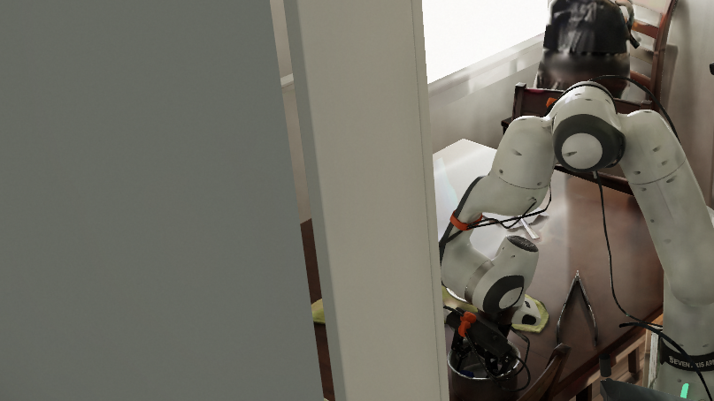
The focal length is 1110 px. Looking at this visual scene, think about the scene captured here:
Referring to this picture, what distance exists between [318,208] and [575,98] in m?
0.901

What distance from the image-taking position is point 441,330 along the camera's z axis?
136.9 centimetres

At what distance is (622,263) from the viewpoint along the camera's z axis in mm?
2763

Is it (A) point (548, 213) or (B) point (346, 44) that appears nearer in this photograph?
(B) point (346, 44)

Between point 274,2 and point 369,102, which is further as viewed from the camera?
point 274,2

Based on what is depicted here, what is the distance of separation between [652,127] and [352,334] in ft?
2.853

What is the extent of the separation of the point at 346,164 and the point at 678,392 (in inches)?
47.51

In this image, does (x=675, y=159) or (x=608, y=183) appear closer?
(x=675, y=159)

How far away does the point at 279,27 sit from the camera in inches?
140.44

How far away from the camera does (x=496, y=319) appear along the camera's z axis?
88.00 inches

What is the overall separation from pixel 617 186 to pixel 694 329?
1248 millimetres

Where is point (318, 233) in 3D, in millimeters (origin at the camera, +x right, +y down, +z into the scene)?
(-42, 35, 1193)

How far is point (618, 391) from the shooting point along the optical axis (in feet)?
5.107

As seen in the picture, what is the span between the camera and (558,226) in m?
2.956

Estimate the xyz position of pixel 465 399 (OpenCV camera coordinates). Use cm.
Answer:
(22.8, 41.8, 232.6)

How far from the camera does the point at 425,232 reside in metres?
1.292

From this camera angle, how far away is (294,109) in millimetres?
3713

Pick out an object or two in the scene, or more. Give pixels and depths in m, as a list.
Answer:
- chair (544, 384): 2.111 m
